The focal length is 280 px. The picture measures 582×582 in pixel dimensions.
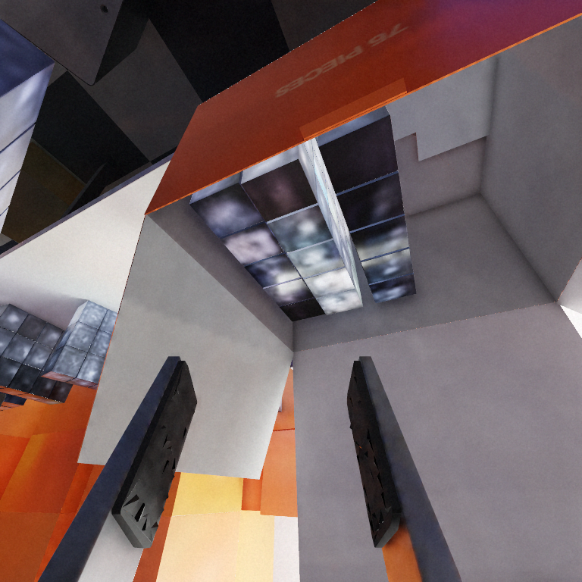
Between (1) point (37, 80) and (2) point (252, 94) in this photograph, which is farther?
(2) point (252, 94)

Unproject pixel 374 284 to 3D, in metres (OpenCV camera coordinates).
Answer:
(0.085, -0.007, 0.279)

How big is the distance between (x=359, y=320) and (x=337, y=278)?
0.076 metres

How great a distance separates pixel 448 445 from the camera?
0.756 feet

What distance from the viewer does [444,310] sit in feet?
0.940

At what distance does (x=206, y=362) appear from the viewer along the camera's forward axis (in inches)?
8.18

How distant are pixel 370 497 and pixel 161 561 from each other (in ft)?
1.921

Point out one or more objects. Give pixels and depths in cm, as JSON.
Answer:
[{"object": "pack", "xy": [372, 193], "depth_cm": 19.6}]

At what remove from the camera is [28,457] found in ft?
2.396

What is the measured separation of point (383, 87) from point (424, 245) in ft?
0.807

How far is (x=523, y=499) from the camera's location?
19.8cm

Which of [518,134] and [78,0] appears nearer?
[518,134]

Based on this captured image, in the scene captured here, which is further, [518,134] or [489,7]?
[518,134]

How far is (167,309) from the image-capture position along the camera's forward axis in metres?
0.180

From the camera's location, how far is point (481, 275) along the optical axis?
290mm

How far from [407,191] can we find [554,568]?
1.139 ft

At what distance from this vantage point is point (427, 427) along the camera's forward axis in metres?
0.242

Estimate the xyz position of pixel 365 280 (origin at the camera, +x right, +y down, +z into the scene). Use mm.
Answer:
(94, -13, 348)
